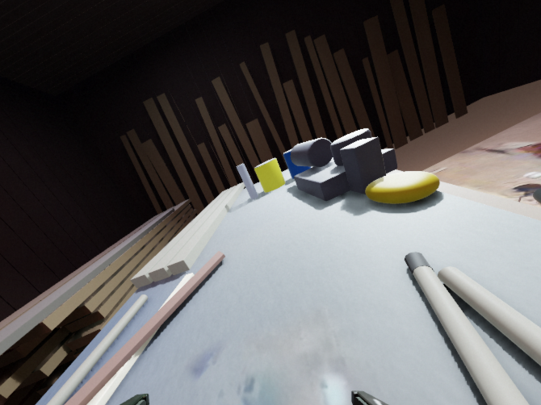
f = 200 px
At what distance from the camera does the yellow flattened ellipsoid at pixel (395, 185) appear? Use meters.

Approximately 0.323 m.

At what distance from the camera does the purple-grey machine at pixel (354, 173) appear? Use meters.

Approximately 0.417 m.

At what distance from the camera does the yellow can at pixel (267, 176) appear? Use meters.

Approximately 0.823 m.

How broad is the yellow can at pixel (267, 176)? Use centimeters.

About 9.8 cm, judging by the image.

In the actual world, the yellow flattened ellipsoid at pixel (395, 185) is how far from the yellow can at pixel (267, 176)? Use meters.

approx 0.548 m

